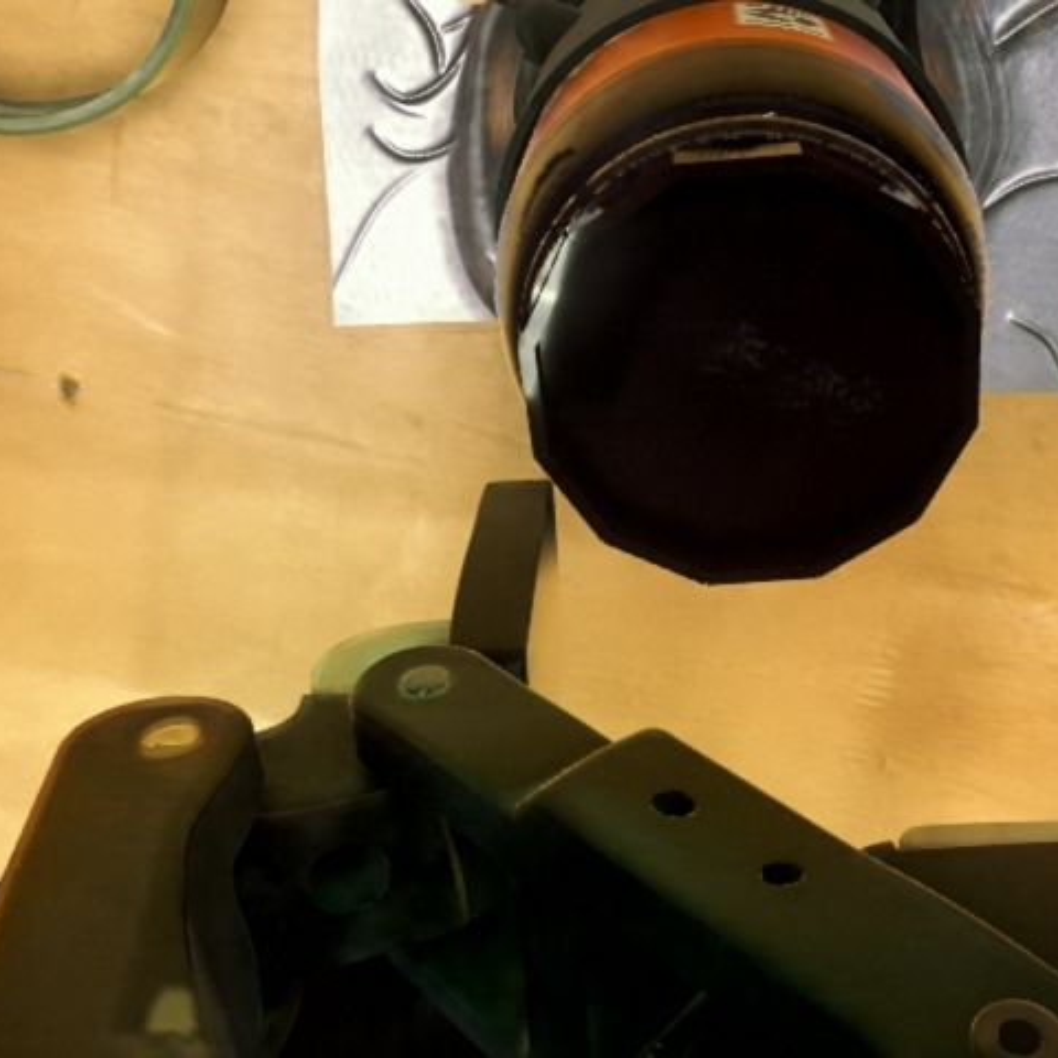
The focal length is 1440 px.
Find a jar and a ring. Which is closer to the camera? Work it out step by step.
Jar: pixel (810, 250), depth ≈ 17.8 cm
Ring: pixel (206, 16), depth ≈ 27.8 cm
Comparison: 17.8 < 27.8
Closer to the camera: jar
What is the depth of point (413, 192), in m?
0.304
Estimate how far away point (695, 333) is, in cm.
18.4
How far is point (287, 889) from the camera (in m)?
0.109
